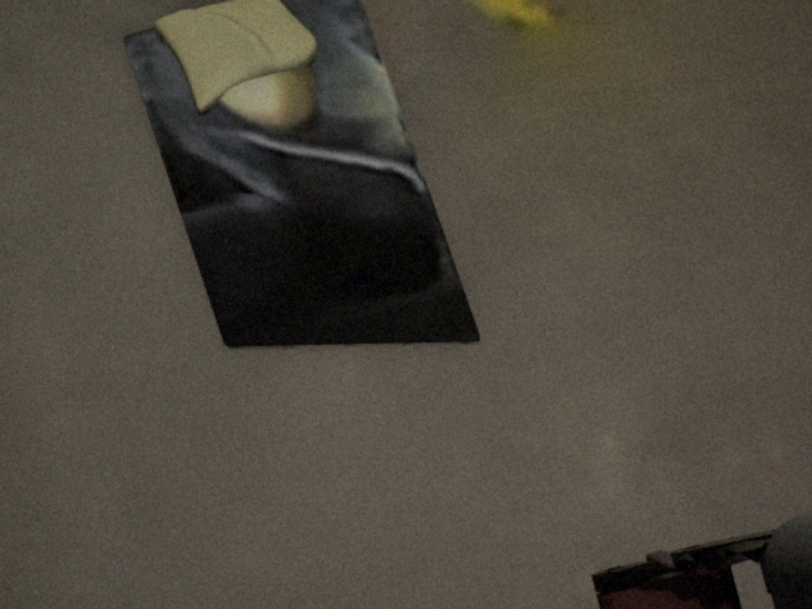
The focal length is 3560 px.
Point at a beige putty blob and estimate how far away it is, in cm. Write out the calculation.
Pixel: (217, 64)
Edge pixels: (180, 65), (294, 17)
Apparent size = √((294 − 180)² + (65 − 17)²) = 124 px
Real size ≈ 3.8 cm
Distance from the camera = focal length × real size / apparent size = 3560 × 3.8 / 124 = 109.1 cm
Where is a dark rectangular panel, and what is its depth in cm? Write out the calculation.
Pixel: (287, 157)
Edge pixels: (184, 227), (414, 150)
Apparent size = √((414 − 184)² + (227 − 150)²) = 243 px
Real size ≈ 7.2 cm
Distance from the camera = focal length × real size / apparent size = 3560 × 7.2 / 243 = 105.5 cm
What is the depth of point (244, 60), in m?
1.068
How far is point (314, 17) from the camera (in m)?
1.085
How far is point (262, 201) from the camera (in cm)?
105.3
